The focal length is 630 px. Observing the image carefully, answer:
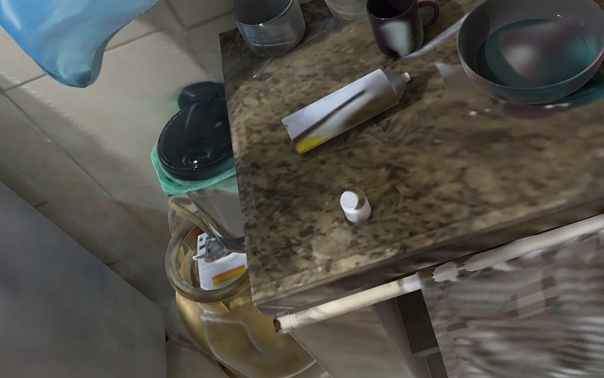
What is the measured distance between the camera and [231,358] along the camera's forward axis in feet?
4.739

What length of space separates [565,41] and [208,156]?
2.076ft

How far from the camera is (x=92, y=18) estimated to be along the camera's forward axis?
0.884 metres

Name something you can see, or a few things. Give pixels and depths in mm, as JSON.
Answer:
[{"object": "small white cap", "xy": [357, 208], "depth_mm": 828}, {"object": "dark bowl", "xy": [564, 41], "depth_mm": 910}, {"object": "white spray can", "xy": [322, 116], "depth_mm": 906}, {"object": "maroon mug", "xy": [405, 24], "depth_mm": 940}, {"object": "clear jar", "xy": [263, 13], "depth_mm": 1136}]

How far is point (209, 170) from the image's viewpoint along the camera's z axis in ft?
3.772

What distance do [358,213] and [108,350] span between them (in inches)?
35.28

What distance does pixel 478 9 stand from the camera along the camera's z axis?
0.939m

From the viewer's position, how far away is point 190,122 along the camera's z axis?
48.02 inches

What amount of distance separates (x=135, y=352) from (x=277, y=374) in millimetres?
363

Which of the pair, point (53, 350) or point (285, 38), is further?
point (53, 350)

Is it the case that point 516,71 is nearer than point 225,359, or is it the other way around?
point 516,71

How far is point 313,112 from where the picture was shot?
91.1 cm

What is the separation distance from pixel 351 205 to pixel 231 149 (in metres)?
0.390

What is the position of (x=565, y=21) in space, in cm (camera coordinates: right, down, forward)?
(40.0, -25.3, 92.9)

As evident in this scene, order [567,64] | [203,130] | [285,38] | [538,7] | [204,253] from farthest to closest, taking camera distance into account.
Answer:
[204,253]
[203,130]
[285,38]
[538,7]
[567,64]

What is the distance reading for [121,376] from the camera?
1499 millimetres

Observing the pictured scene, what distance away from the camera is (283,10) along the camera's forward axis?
1132 millimetres

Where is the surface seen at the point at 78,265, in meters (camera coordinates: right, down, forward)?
(-0.514, 0.177, 1.473)
